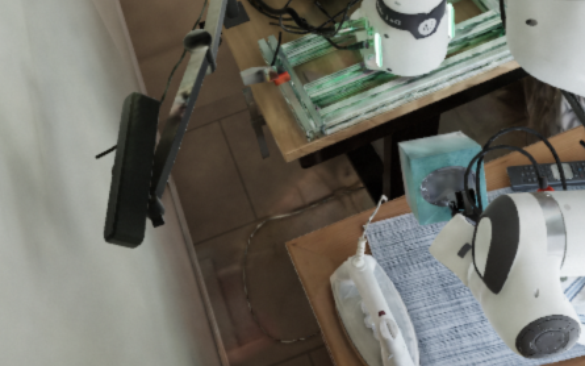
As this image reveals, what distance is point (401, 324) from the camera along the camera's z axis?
0.993 metres

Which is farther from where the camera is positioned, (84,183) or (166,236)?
(166,236)

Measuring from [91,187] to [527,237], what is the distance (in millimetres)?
647

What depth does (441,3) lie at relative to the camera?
1.037m

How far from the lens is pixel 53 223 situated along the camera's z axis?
0.690m

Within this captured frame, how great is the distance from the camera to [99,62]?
148.1 centimetres

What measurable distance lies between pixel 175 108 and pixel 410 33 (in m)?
0.509

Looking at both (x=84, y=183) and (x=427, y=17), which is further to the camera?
(x=427, y=17)

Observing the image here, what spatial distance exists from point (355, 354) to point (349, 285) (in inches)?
4.77

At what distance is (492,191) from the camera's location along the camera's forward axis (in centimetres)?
115.0

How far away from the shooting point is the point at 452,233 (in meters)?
0.757

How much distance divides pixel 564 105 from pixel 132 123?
115.9 cm

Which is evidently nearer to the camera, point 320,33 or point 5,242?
point 5,242

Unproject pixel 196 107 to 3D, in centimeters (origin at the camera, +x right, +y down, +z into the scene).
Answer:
(-35.9, -28.2, 218.8)

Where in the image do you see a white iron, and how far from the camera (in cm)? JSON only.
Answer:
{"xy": [355, 282], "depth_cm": 96.1}

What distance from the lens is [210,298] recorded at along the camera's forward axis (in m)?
1.771

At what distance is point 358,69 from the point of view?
1.186 m

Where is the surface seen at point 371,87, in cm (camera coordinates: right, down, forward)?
(15.9, -19.3, 120.5)
